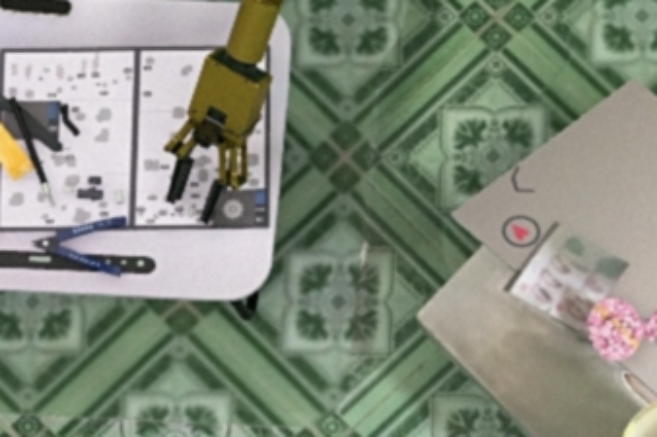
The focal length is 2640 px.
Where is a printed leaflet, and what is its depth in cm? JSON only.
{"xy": [553, 288], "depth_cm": 356.8}
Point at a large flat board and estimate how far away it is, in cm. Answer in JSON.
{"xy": [615, 189], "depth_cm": 360.9}
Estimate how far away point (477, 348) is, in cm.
356.3
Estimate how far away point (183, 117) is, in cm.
360.8
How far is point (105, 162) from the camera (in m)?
3.591
